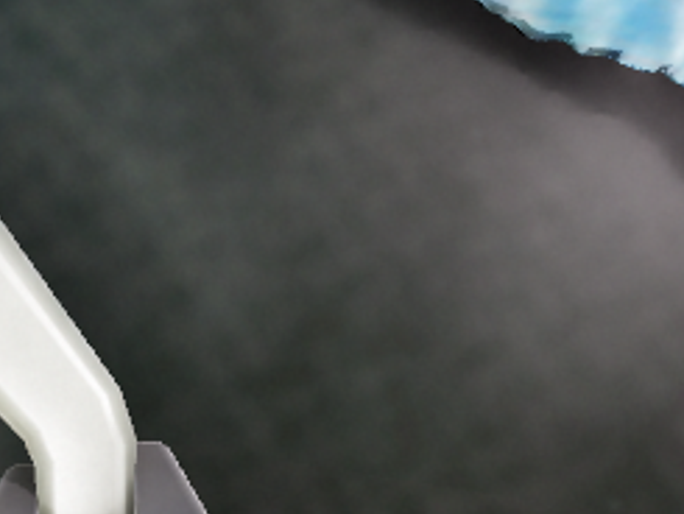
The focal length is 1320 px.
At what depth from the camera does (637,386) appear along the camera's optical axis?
0.169 meters

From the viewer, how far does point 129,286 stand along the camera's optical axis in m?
0.160

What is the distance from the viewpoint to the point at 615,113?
0.570 ft

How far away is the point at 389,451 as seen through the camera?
0.163m

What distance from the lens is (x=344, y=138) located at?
0.548 feet

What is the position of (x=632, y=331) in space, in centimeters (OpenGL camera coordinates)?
(3.4, -0.9, -17.0)

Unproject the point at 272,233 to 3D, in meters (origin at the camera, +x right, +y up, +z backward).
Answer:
(-0.009, 0.003, -0.164)

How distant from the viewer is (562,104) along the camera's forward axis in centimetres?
17.3

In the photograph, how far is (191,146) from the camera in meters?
0.163

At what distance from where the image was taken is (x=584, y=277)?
0.558ft

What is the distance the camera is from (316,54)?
168mm

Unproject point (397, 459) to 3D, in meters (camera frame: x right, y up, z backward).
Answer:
(0.006, -0.024, -0.163)
